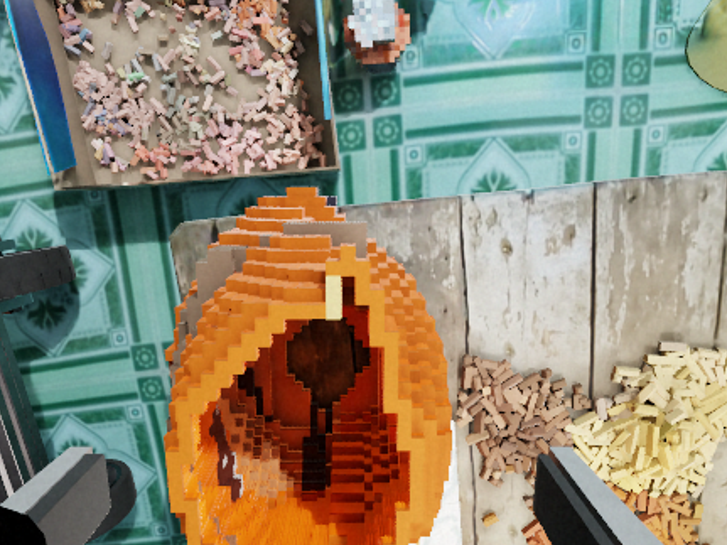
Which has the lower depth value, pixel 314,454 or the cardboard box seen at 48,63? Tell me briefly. Pixel 314,454, I think.
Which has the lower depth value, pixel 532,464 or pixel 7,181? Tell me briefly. Pixel 532,464, I think.
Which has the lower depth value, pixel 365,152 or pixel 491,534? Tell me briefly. Pixel 491,534, I think.
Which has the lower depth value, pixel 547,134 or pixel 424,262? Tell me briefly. Pixel 424,262, I think.
